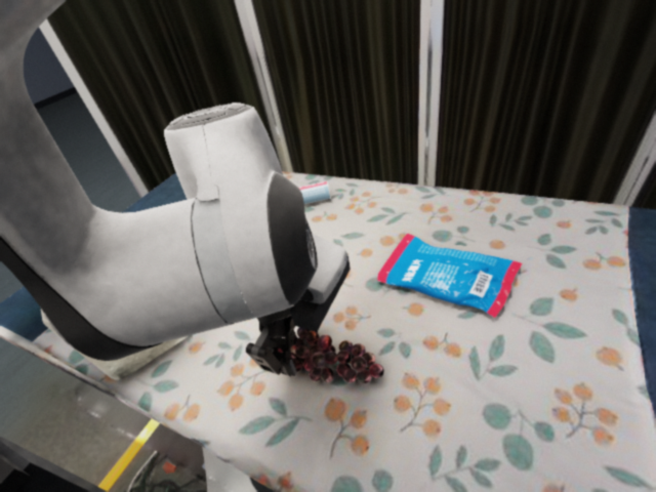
1. Out of the surface at (286, 394) and the surface at (585, 482), which is closer in? Answer in JSON.
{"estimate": "surface at (585, 482)"}
2. Out of the surface at (329, 43) and the surface at (378, 360), which is closer in? Answer in JSON.
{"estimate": "surface at (378, 360)"}
3. Out of the surface at (103, 98) and the surface at (597, 425), which is closer in? Answer in JSON.
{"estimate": "surface at (597, 425)"}
